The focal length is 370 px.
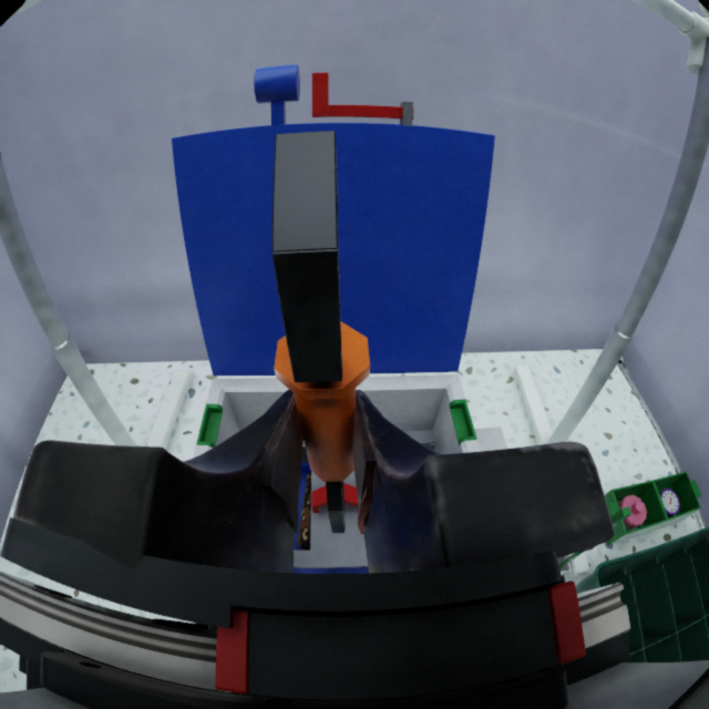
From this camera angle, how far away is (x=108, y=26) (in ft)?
0.786

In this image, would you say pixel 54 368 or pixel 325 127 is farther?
pixel 54 368

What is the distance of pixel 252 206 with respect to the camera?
226 millimetres

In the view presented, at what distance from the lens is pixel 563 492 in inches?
1.27

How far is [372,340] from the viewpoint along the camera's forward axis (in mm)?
291

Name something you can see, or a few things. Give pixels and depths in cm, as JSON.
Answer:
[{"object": "pink lid", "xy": [639, 517], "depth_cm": 36.5}]

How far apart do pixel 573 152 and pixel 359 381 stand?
1.684 feet

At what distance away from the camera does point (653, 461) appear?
46.1cm

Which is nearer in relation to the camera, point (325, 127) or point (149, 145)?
point (325, 127)

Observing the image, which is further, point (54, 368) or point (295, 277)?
point (54, 368)

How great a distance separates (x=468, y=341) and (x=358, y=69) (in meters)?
0.477

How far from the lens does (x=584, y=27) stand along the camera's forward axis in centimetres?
26.7

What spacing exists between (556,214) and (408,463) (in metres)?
0.547

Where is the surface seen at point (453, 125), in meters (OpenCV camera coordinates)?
(0.122, -0.283, 0.383)

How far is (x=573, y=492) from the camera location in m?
0.032

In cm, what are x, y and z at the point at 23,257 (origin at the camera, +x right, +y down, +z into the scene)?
(-26.7, -7.8, 20.5)

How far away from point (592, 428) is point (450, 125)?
0.508m

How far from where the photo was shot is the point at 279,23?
0.933 ft
